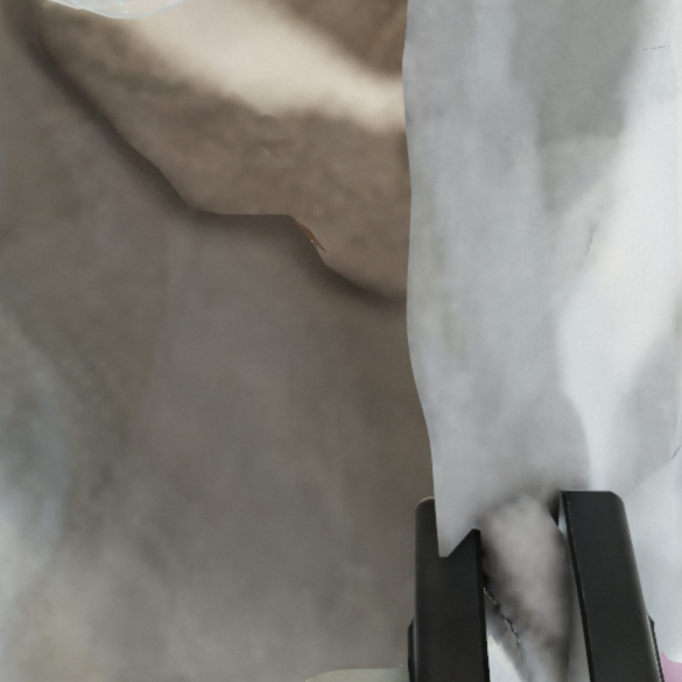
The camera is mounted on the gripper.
[INFO] 3D distance between the point at (x=412, y=401) and the point at (x=410, y=253): 11.0 cm.
[INFO] camera range to the point at (x=394, y=341): 27.1 cm.
[INFO] the point at (x=327, y=205) distance to camera: 26.8 cm.
[INFO] nearer to lens (the point at (x=576, y=267) / the point at (x=412, y=401)): The point at (x=576, y=267).
[INFO] the point at (x=129, y=638) camera range: 19.4 cm.
[INFO] range to the point at (x=410, y=253): 15.0 cm.
[INFO] the point at (x=564, y=132) distance to camera: 15.8 cm.
